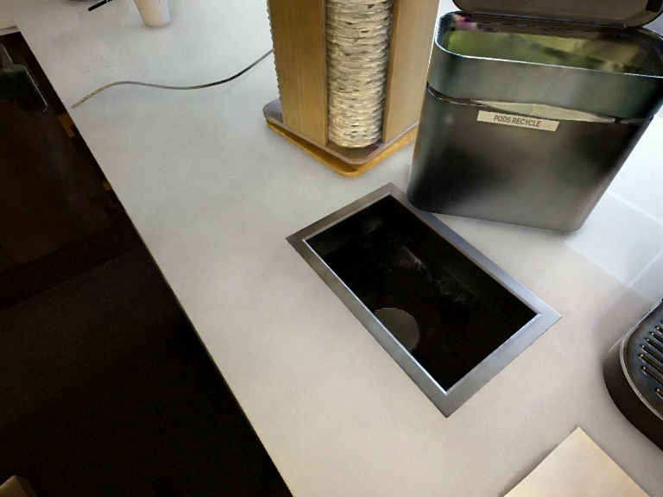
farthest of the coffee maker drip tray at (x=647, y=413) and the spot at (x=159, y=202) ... spot at (x=159, y=202)
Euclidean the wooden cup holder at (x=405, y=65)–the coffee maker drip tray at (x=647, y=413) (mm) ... 472
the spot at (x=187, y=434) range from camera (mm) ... 1210
